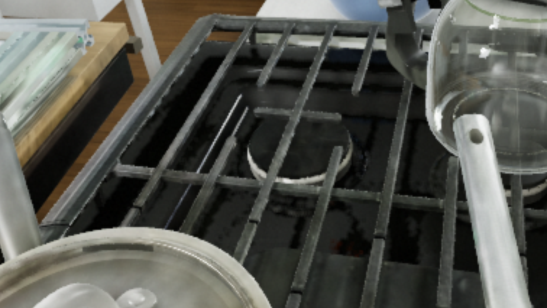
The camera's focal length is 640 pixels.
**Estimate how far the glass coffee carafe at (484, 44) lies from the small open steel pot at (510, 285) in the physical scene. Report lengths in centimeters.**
20.1

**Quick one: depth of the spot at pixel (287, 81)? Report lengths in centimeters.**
75.5

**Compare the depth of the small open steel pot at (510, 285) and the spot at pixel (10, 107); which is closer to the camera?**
small open steel pot at (510, 285)

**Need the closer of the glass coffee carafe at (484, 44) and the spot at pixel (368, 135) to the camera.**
glass coffee carafe at (484, 44)

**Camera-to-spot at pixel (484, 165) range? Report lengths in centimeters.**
38.4

